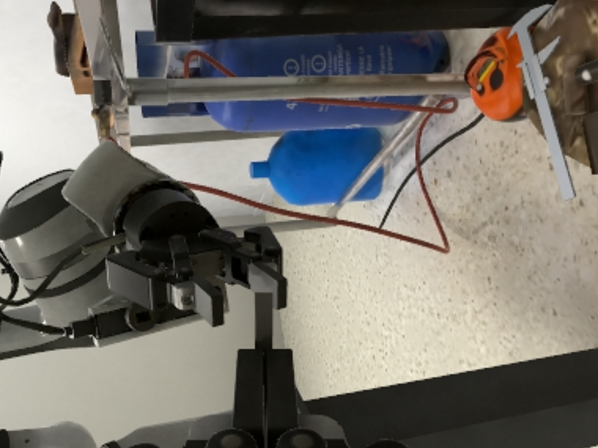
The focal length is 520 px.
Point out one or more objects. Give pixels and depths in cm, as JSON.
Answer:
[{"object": "silver vernier caliper", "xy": [532, 60], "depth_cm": 65.0}]

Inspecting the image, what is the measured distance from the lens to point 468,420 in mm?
803

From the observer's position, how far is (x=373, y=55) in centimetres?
134.9

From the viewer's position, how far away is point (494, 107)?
1.11m

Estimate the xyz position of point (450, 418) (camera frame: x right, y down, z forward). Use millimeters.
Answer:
(230, 300, 804)

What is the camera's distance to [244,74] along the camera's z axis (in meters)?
1.25

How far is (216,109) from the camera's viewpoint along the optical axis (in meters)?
1.33

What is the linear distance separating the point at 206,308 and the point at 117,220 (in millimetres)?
173

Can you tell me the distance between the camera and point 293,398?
13.8 cm

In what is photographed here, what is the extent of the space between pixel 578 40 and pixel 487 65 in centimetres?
53.2

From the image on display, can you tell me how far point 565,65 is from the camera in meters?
0.59

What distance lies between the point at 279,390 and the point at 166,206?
0.995 feet

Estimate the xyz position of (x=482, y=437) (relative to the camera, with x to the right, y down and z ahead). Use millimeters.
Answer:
(281, 333, 815)

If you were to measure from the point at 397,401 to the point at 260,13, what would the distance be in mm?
656

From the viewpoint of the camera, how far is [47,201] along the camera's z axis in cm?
47.8
